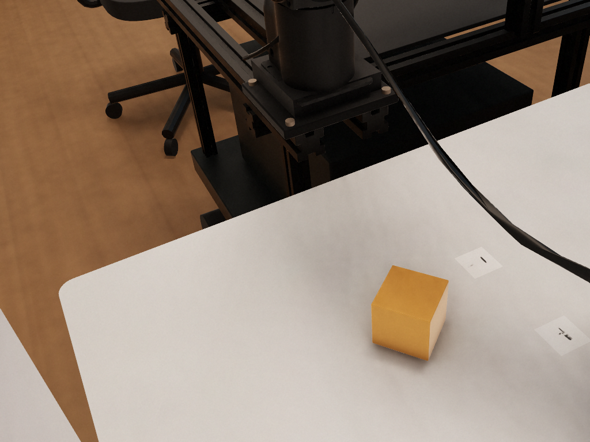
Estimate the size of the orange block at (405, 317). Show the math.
True size ≈ 5.5 cm
Opposite edges: (395, 350), (421, 272)
Size in the image = √((421 − 395)² + (350 − 272)²) = 82 px
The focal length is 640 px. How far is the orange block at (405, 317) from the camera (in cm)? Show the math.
Distance from the camera = focal length × true size / size in the image = 640 × 5.5 / 82 = 42.9 cm
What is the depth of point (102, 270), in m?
0.528
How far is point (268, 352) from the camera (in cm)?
44.6
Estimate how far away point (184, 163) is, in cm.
198.7
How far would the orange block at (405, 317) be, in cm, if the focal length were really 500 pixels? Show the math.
Distance from the camera = focal length × true size / size in the image = 500 × 5.5 / 82 = 33.5 cm
